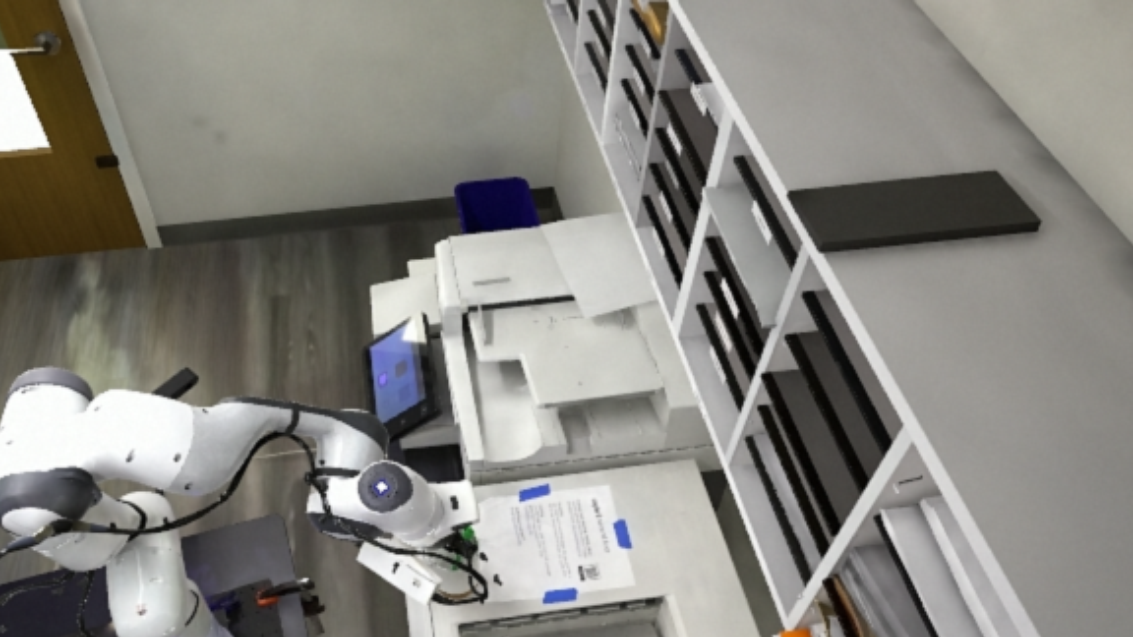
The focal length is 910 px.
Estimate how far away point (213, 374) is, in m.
3.282
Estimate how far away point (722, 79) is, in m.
1.121
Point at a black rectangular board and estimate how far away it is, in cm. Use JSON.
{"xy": [829, 211], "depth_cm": 94.5}
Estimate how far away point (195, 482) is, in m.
1.104
